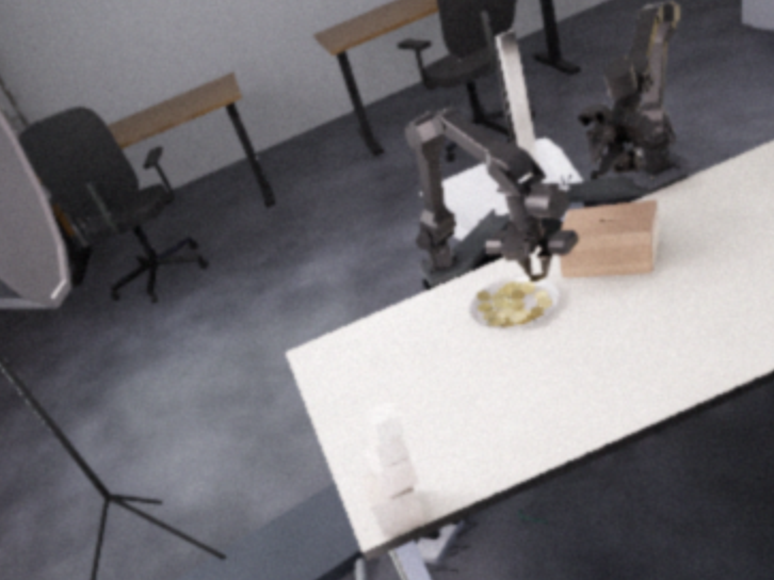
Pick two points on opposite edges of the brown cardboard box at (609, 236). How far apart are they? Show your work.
Physical span ≈ 16.2 cm
Opposite edges: (608, 204), (611, 274)
Span in pixels = √((611 - 608)² + (274 - 204)²) = 70 px
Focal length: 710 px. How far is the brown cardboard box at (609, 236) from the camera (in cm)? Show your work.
Depth = focal length × physical span / span in pixels = 710 × 16.2 / 70 = 164.3 cm
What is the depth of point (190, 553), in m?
2.43
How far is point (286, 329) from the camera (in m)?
3.38
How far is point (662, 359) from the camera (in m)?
1.33
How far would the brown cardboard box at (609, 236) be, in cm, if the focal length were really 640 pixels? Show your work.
Depth = focal length × physical span / span in pixels = 640 × 16.2 / 70 = 148.1 cm
